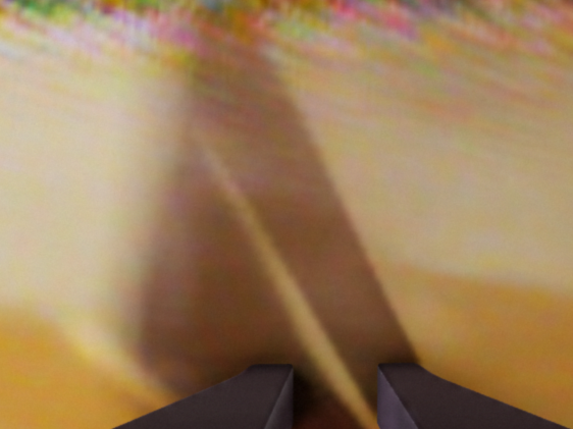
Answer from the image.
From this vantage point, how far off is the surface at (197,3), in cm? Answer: 15.4 cm
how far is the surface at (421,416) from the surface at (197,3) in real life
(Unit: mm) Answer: 69 mm
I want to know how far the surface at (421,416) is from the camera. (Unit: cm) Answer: 12.1 cm
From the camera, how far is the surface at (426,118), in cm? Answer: 15.2 cm
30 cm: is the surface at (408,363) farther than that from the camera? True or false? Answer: False
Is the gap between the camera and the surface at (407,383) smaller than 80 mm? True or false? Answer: False
